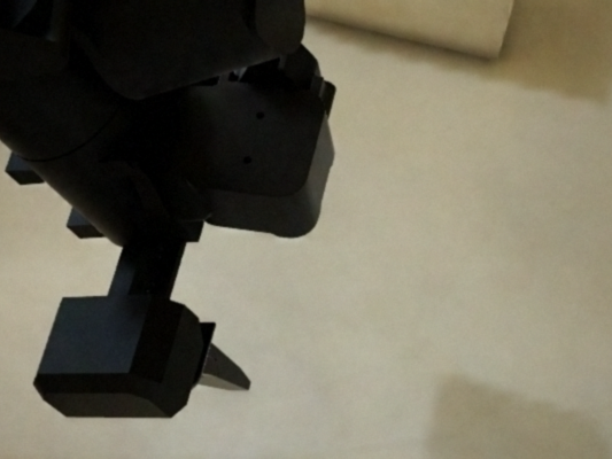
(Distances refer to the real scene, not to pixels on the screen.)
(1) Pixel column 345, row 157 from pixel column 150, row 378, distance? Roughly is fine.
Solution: 33 cm
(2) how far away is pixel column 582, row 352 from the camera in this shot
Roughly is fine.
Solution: 85 cm
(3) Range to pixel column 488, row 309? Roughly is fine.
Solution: 86 cm
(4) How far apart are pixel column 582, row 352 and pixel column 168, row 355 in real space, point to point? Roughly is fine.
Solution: 32 cm
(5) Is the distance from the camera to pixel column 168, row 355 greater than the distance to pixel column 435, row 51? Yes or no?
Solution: no
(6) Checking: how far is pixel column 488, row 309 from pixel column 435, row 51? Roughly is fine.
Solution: 17 cm
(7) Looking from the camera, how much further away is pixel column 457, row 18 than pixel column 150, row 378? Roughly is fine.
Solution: 32 cm
